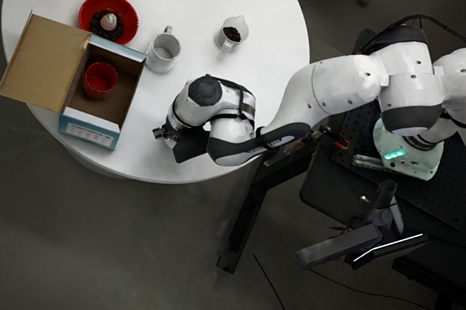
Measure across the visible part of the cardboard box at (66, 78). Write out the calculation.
Actual size ≈ 34.2 cm
Opposite edges: (11, 57), (131, 104)
Size in pixels = √((131 - 11)² + (104 - 57)²) = 129 px
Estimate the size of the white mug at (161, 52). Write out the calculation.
Actual size ≈ 12.2 cm
Opposite edges: (151, 70), (173, 35)
Size in pixels = √((173 - 151)² + (70 - 35)²) = 41 px
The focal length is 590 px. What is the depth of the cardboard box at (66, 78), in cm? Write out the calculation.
Distance = focal length · actual size / size in pixels = 590 · 34.2 / 129 = 156.4 cm
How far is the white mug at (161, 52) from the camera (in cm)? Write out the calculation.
Distance = focal length · actual size / size in pixels = 590 · 12.2 / 41 = 175.6 cm
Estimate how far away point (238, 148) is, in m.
1.255
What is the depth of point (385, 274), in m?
2.594
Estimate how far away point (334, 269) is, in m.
2.511
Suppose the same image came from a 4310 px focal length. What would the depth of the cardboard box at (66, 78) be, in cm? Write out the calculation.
Distance = focal length · actual size / size in pixels = 4310 · 34.2 / 129 = 1142.7 cm
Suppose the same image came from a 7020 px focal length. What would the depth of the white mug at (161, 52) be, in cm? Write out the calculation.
Distance = focal length · actual size / size in pixels = 7020 · 12.2 / 41 = 2088.9 cm
